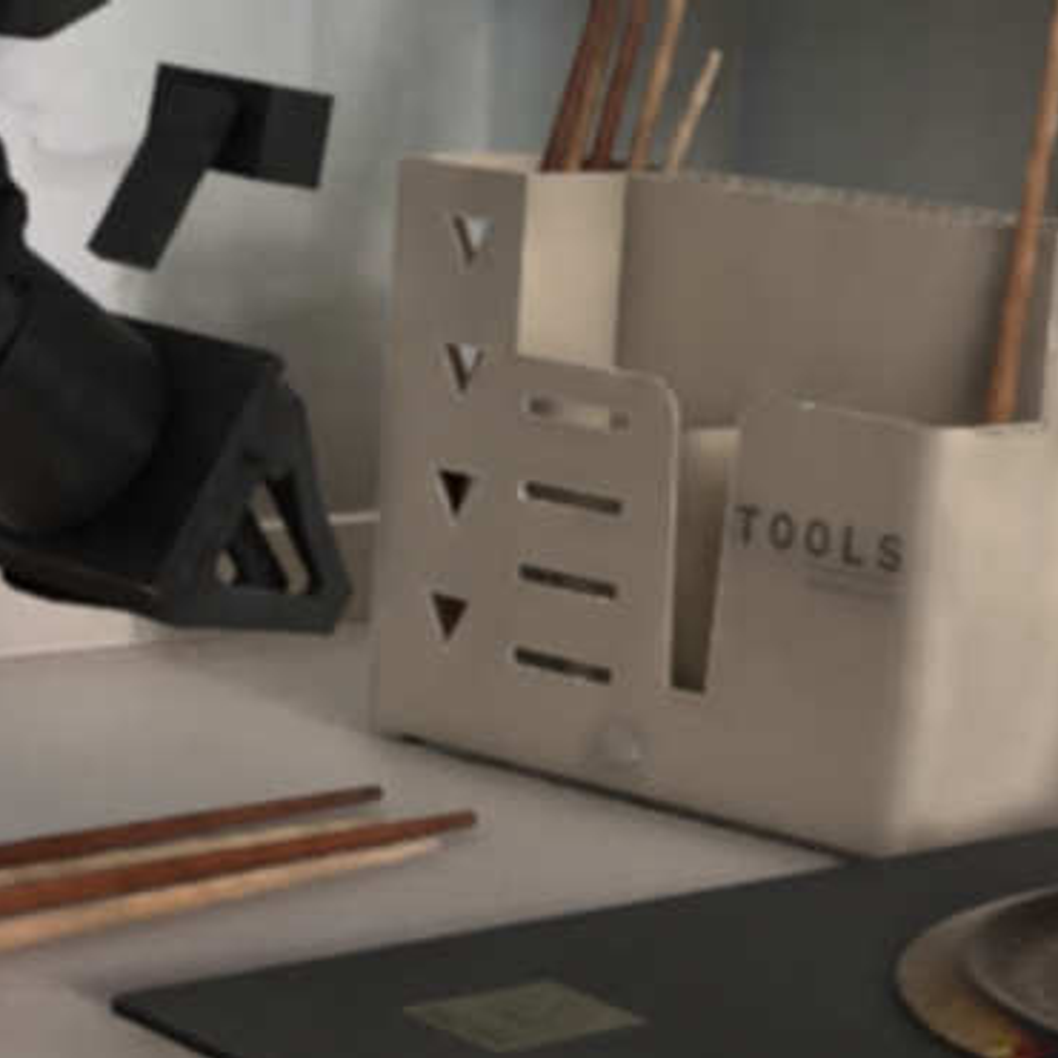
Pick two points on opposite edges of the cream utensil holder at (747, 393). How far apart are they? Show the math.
True span ≈ 18.4 cm
Edges: (706, 812), (764, 180)
Span in the image = √((764 − 706)² + (812 − 180)²) = 635 px
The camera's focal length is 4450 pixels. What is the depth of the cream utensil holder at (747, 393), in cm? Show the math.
Distance = focal length × true span ÷ span in the image = 4450 × 18.4 ÷ 635 = 128.9 cm
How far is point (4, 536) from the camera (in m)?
1.095
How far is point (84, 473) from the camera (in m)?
1.071
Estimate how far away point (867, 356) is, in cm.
126.9
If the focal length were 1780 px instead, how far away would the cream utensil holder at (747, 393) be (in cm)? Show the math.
Distance = focal length × true span ÷ span in the image = 1780 × 18.4 ÷ 635 = 51.6 cm
